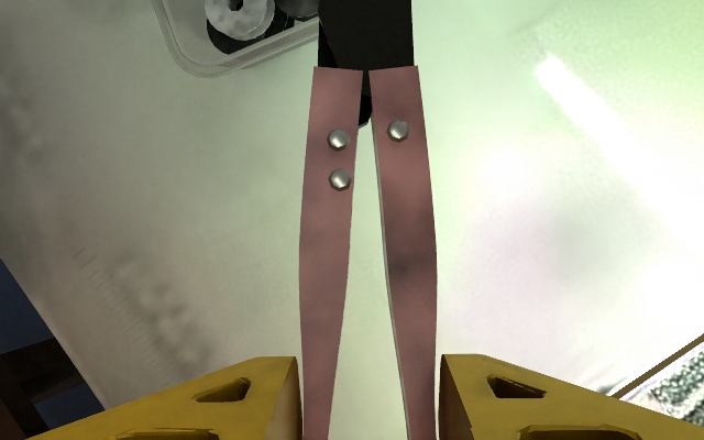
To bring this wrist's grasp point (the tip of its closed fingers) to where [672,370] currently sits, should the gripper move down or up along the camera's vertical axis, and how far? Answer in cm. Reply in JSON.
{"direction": "down", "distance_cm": 2.7}

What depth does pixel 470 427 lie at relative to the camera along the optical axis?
0.247ft

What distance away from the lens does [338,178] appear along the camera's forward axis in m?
0.10

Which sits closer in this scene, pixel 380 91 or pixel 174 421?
pixel 174 421

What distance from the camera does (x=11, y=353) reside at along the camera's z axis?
68.3 cm

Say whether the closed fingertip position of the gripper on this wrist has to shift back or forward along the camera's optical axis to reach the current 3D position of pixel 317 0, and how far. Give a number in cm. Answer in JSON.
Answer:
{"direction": "forward", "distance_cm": 15.6}

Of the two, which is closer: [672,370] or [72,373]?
[672,370]

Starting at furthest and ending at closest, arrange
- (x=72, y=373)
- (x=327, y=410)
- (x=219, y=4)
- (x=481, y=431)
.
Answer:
(x=72, y=373) → (x=219, y=4) → (x=327, y=410) → (x=481, y=431)

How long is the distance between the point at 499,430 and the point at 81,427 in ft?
0.13

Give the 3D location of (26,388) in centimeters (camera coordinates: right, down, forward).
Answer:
(-29.4, 15.3, 71.1)

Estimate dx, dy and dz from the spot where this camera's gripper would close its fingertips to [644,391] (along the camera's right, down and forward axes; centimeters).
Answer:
(9.3, 3.5, 15.7)

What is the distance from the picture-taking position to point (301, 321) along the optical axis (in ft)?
0.32

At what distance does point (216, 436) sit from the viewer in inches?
2.93

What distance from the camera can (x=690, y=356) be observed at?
0.831ft

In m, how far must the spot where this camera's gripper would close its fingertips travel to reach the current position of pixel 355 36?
0.04

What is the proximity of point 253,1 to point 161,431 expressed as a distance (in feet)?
0.65

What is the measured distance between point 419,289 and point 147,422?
36 millimetres

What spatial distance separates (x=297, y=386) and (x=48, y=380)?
2.353 ft

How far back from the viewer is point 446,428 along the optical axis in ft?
0.31

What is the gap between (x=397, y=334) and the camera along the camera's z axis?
0.10 m

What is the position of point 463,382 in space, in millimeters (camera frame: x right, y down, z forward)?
(12, 17, 85)

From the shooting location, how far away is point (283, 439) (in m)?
0.09

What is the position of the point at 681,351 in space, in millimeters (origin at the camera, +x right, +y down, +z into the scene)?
(107, 43, 254)

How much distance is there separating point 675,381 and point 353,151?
0.20 meters

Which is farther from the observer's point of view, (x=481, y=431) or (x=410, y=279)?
(x=410, y=279)

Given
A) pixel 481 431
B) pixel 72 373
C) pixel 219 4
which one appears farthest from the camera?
pixel 72 373
